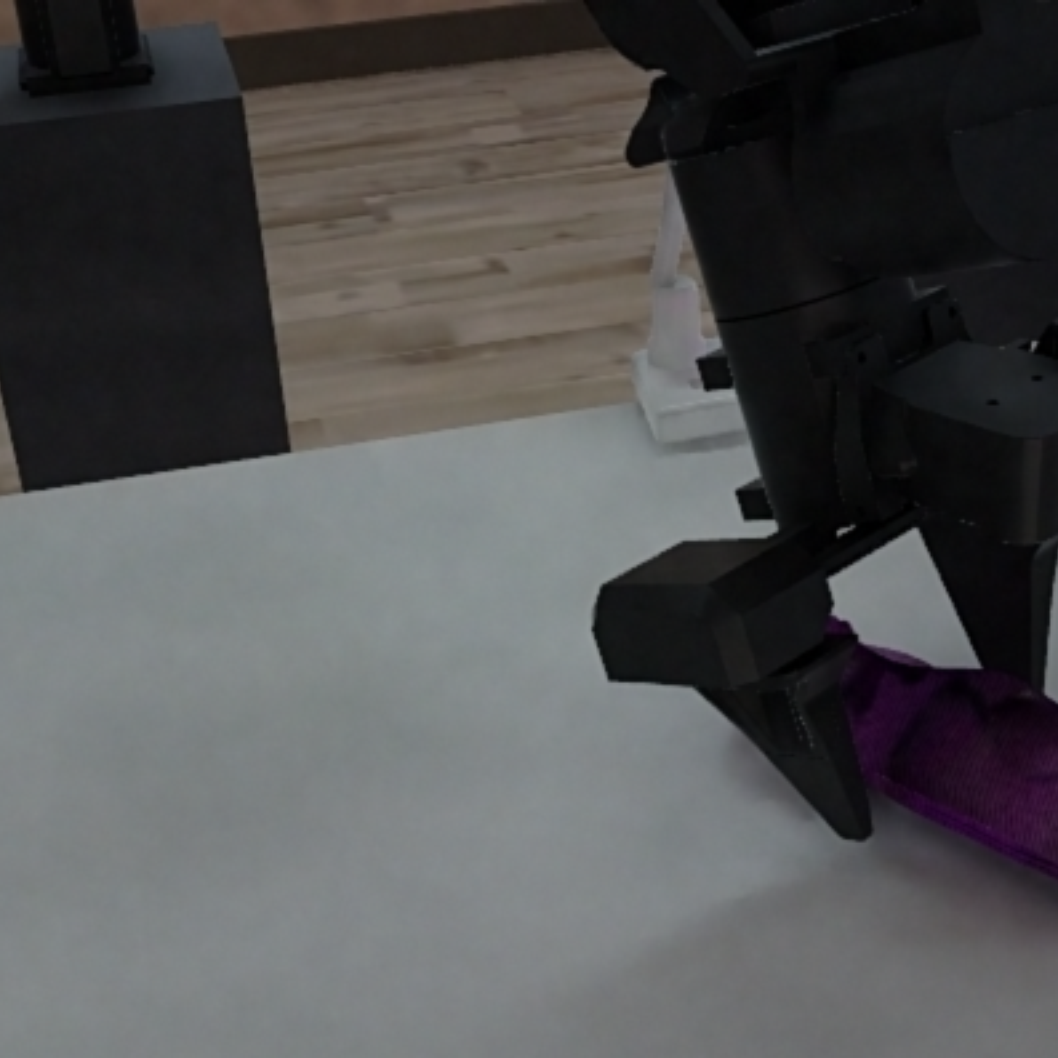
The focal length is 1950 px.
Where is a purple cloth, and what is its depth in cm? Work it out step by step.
Location: (1040, 771)
Edge pixels: (966, 836), (1036, 690)
Apparent size = √((1036 − 966)² + (836 − 690)²) = 162 px
Physical size ≈ 4.9 cm
Depth = focal length × physical size ÷ apparent size = 1950 × 4.9 ÷ 162 = 59.0 cm
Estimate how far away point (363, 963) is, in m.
0.558
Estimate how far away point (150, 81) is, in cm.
95.1
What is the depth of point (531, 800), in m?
0.618
